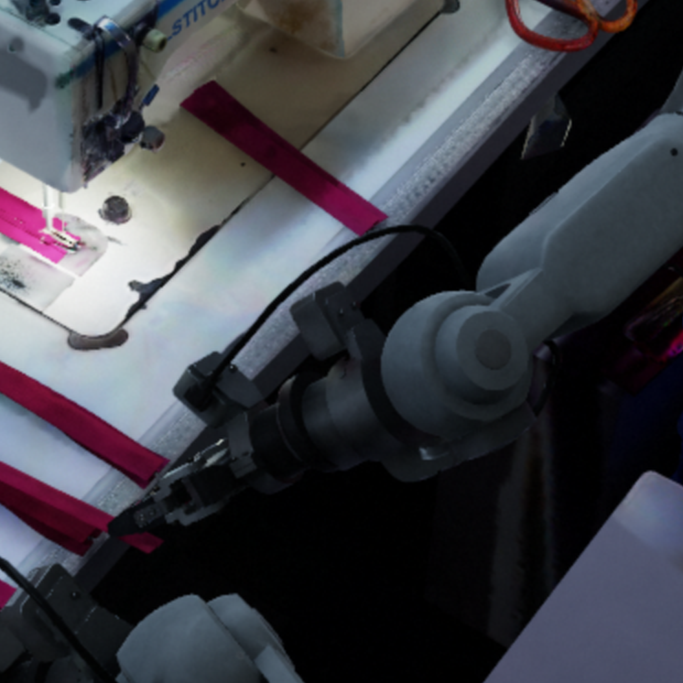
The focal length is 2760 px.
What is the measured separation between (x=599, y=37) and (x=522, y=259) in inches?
25.05

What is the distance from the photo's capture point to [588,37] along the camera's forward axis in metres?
2.337

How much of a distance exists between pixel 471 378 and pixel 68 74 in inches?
16.79

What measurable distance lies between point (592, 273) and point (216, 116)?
0.558 m

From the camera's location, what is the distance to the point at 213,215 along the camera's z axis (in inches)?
86.55

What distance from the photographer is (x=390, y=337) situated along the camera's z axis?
1.784 metres

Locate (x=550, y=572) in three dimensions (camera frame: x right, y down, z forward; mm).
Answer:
(205, 227, 2729)

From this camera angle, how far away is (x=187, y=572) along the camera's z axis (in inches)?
110.74

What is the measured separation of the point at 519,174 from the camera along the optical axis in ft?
9.931

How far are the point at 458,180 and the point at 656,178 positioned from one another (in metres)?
0.438

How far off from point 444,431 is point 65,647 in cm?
33.2

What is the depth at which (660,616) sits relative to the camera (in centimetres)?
233.8

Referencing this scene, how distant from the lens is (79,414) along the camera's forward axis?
2.047 m

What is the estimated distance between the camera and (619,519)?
7.886ft

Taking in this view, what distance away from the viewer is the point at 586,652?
2.309 metres

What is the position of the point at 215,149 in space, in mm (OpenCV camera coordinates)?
(-103, -157, 2247)

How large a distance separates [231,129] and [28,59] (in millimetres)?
297

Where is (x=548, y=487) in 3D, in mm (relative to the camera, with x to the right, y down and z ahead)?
(197, 140, 2644)
